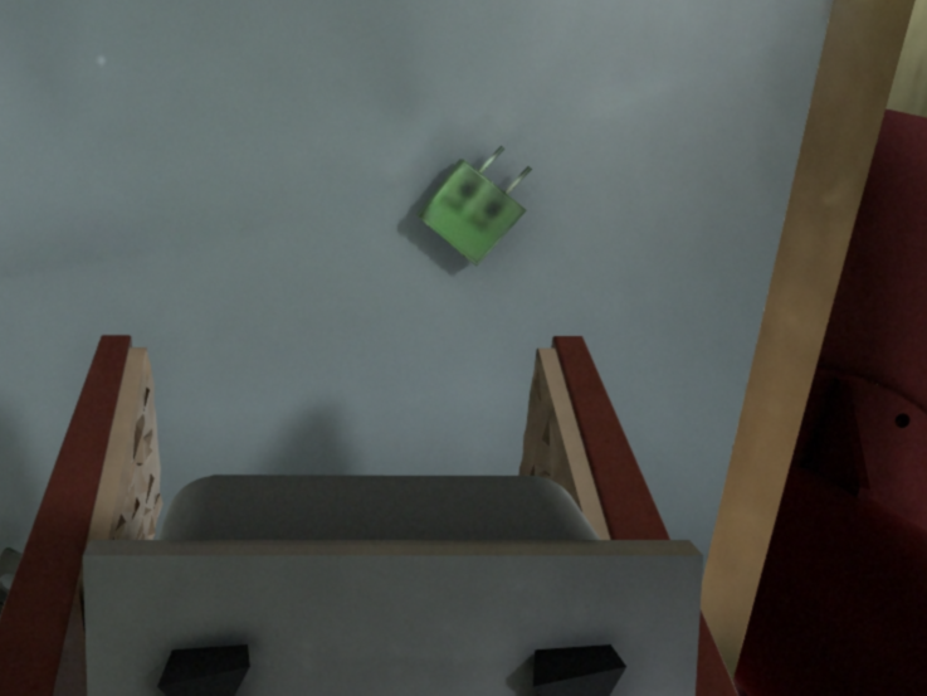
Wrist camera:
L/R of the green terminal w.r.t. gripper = right
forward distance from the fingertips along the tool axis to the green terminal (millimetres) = 52
